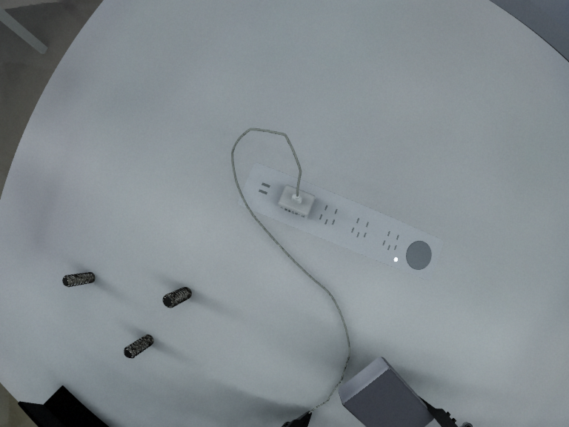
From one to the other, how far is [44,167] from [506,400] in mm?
872

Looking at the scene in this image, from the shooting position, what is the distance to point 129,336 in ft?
1.088

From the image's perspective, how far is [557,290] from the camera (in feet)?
1.054

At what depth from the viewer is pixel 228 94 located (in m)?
0.361

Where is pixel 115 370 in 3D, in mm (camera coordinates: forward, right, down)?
(327, -249, 231)

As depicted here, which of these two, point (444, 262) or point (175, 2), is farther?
point (175, 2)

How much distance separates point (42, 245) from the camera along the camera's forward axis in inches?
13.65

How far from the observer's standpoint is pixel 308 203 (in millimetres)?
309

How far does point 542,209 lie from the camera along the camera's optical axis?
0.336 m

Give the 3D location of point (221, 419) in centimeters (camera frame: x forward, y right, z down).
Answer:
(31.8, -8.6, 28.5)

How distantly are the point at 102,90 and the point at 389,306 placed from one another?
0.531 metres

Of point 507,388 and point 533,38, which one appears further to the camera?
point 533,38

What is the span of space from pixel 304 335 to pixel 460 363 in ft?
0.778

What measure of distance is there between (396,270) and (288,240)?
140 mm

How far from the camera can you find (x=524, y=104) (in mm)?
353

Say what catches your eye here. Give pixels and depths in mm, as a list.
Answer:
- white charger plug (304, 208): 309 mm
- small grey box (382, 401): 223 mm

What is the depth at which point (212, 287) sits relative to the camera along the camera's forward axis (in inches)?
13.26
